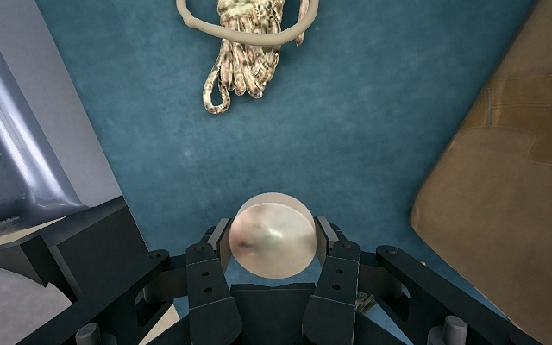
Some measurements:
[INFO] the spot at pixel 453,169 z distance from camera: 17 centimeters.
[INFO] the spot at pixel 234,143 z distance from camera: 20 centimeters.
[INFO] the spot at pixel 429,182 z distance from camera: 19 centimeters.
